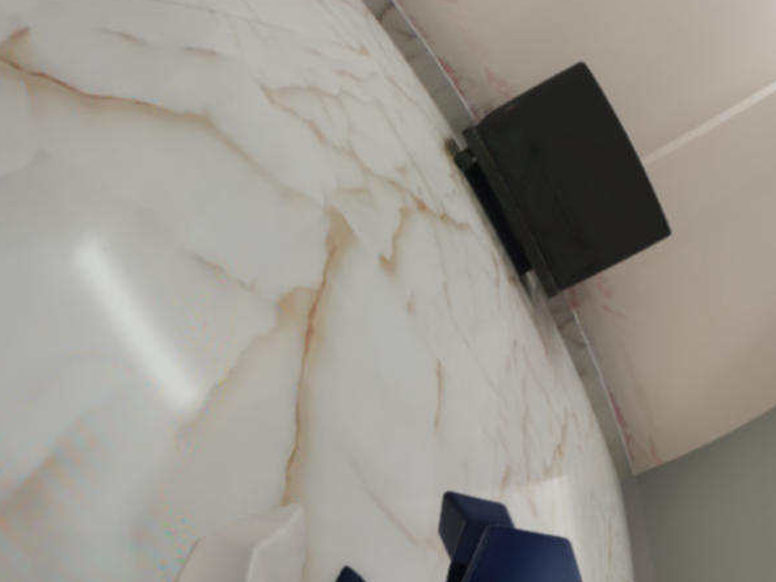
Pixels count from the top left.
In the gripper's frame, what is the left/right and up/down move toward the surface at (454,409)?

The in-plane displacement from the gripper axis to the surface at (454,409) amounts to 8.3 centimetres to the right and 15.5 centimetres down.

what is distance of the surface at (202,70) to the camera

Roughly 28.6 centimetres from the viewpoint.

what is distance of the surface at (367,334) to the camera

Roughly 31.9 centimetres from the viewpoint.

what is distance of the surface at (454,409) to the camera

Roughly 38.7 centimetres from the viewpoint.

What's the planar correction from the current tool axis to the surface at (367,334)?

You'd move 0.6 centimetres to the left and 4.9 centimetres down.

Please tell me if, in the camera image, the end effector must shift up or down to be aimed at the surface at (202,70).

Up, in the image.

